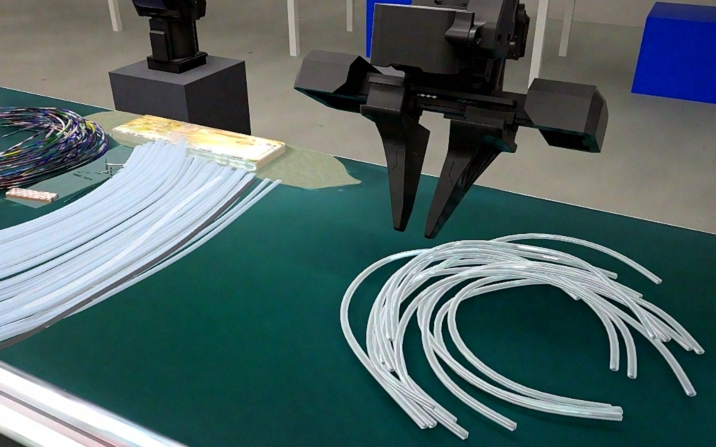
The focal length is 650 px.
**Work out whether the point at (x=197, y=79) or the point at (x=586, y=130) is the more distant one.**
The point at (x=197, y=79).

**Tell me the distance from the viewpoint to the long white strand @ (x=430, y=288).**
42.7 centimeters.

**Depth estimate for the point at (x=147, y=3), please.**
89.1 centimeters.

**how far away is the point at (x=169, y=60) from the camera in this shot**
92.8 centimeters.

**the point at (x=445, y=202) vs the point at (x=444, y=67), which is further away**
The point at (x=445, y=202).

**What depth would a depth sensor at the camera report for the point at (x=3, y=374)?**
37.2 centimeters.

**How long would a straight line from the point at (x=444, y=67) to the long white strand @ (x=430, y=288) be?**
15.8 centimeters.

**Measure the point at (x=197, y=79) to the point at (x=169, y=60), straight line.**
5.9 centimeters.

